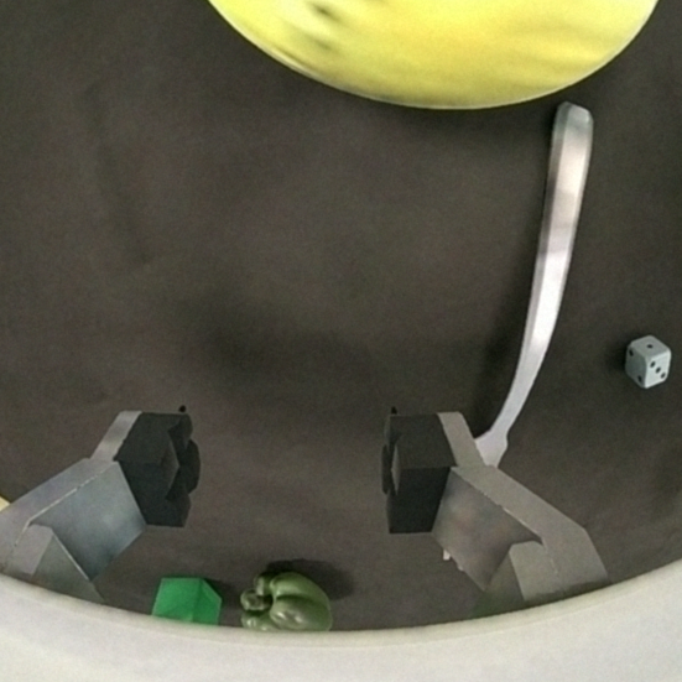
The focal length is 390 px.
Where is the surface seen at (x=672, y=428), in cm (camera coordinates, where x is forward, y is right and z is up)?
(16.6, 19.5, -4.6)

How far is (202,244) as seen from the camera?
118mm

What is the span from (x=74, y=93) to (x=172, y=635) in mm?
148

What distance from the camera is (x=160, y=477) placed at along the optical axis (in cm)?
5.9

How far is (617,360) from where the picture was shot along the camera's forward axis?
0.144 m

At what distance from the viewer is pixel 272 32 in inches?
1.84

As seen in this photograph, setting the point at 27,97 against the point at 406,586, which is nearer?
the point at 27,97

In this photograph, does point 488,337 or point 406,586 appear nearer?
point 488,337

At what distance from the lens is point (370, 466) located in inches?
6.38

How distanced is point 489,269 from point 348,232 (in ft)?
0.162

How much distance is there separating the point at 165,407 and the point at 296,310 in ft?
0.227

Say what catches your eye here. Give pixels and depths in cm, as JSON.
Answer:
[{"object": "dice", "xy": [649, 358], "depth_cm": 12.6}, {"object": "thin grey utensil", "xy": [539, 334], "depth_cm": 12.5}]

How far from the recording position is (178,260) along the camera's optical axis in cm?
12.0

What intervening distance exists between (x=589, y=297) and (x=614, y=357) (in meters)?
0.035

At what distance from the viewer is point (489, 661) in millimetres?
24

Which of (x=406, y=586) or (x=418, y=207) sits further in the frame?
(x=406, y=586)

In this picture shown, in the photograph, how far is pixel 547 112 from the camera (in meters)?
0.101

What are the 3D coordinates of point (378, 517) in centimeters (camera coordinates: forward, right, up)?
(17.9, 1.9, -8.7)
